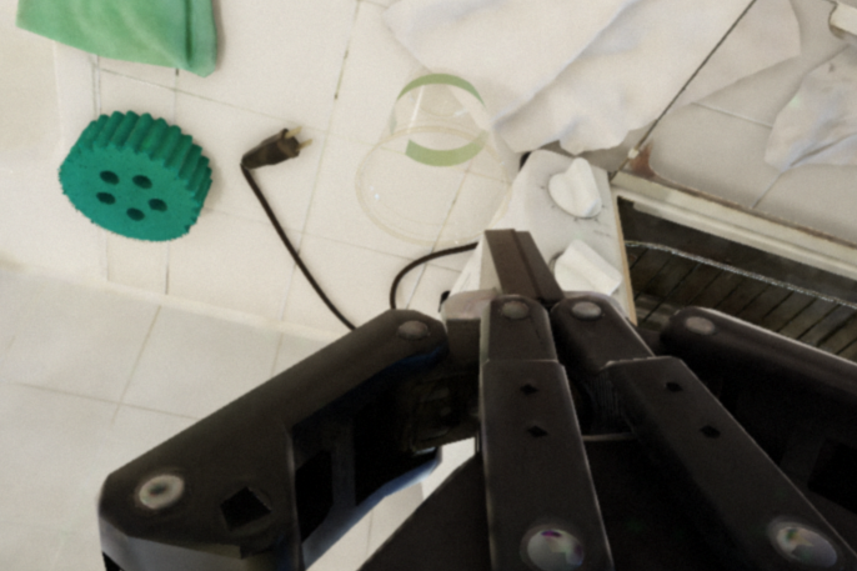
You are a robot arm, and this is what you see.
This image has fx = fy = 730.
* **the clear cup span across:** 8.7 cm
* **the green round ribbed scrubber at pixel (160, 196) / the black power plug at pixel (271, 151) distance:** 9.1 cm
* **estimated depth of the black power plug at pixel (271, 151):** 54.0 cm
